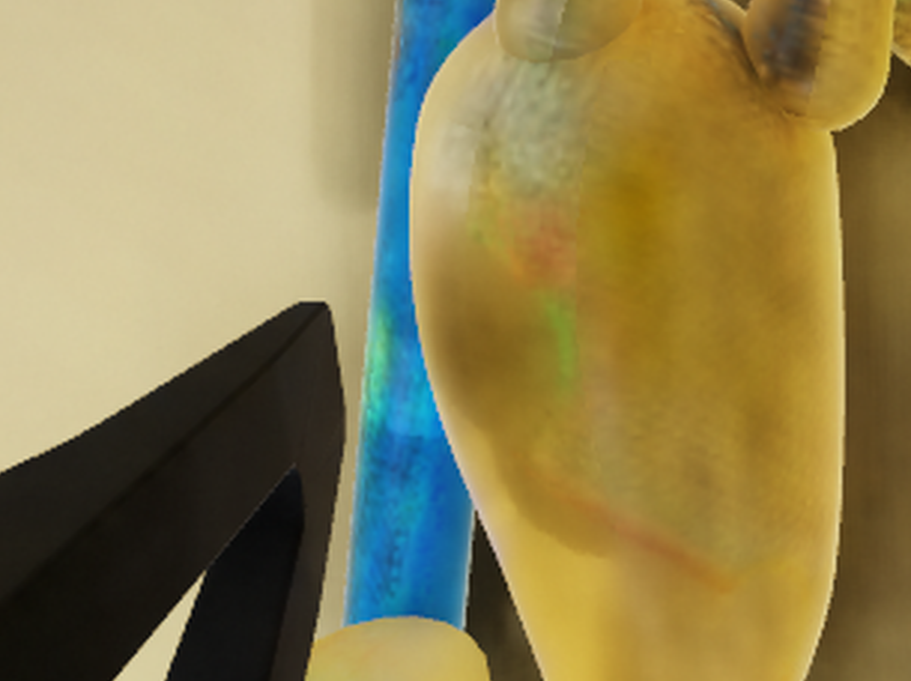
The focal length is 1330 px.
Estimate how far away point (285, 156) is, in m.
0.152
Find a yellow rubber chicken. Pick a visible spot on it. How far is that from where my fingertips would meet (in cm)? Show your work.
Where the fingertips would meet: pixel (639, 363), depth ≈ 11.6 cm
Yellow rubber chicken: pixel (652, 485), depth ≈ 11.6 cm
Ahead = object depth − fingertip depth = 11.6 − 11.6 = 0.0 cm
Right of the fingertips ≈ 0.1 cm
Down from the fingertips ≈ 1.1 cm
Distance = √(ahead² + right² + down²) = √(0.0² + 0.1² + 1.1²) = 1.1 cm
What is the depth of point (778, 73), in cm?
11.7
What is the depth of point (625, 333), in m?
0.112
